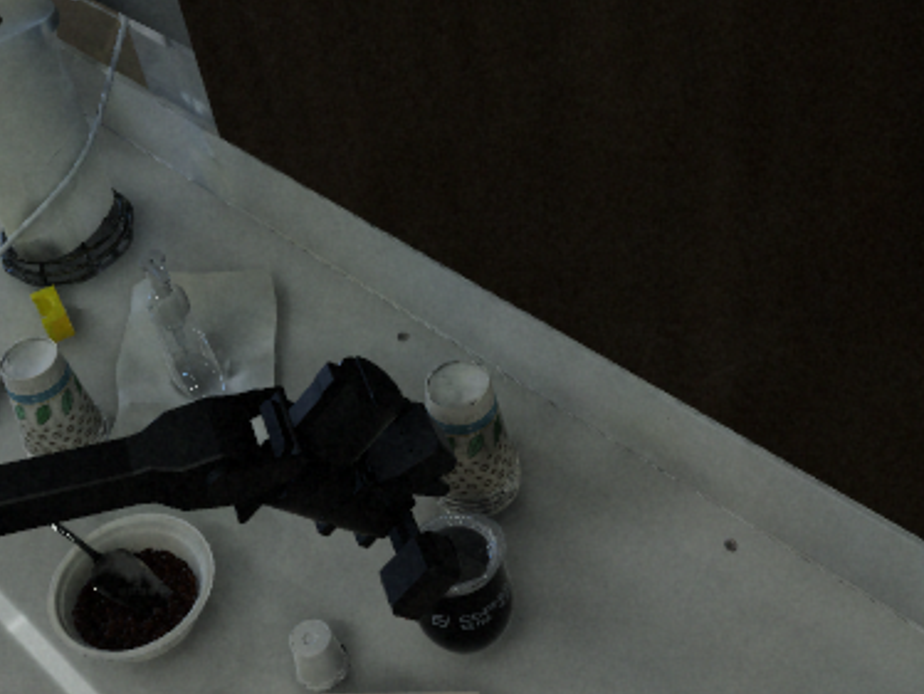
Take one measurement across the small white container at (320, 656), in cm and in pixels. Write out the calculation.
Actual size ≈ 6.2 cm
Edges: (314, 620), (326, 688)
Size in the image = √((326 − 314)² + (688 − 620)²) = 69 px
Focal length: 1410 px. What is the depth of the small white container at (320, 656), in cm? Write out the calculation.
Depth = focal length × actual size ÷ size in the image = 1410 × 6.2 ÷ 69 = 126.7 cm
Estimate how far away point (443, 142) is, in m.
0.655
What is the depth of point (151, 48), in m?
1.703
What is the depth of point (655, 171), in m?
0.552
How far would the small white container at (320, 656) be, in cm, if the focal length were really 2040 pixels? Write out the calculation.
Depth = focal length × actual size ÷ size in the image = 2040 × 6.2 ÷ 69 = 183.3 cm
